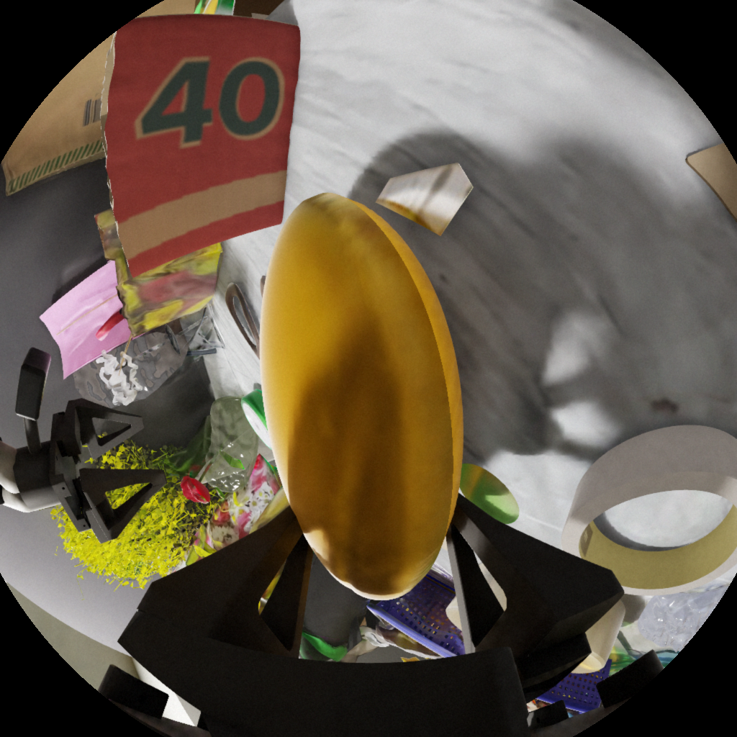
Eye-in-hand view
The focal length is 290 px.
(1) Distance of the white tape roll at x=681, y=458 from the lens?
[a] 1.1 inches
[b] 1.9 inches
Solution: b
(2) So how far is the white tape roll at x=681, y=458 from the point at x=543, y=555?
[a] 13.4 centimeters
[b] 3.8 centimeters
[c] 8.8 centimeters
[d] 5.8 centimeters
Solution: d
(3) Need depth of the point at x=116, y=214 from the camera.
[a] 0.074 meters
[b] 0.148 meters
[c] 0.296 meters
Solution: a
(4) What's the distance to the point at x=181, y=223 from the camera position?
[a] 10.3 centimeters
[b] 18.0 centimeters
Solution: a
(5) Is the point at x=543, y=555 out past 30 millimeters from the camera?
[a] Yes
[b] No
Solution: a
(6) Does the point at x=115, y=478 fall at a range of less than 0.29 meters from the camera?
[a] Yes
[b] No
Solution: a
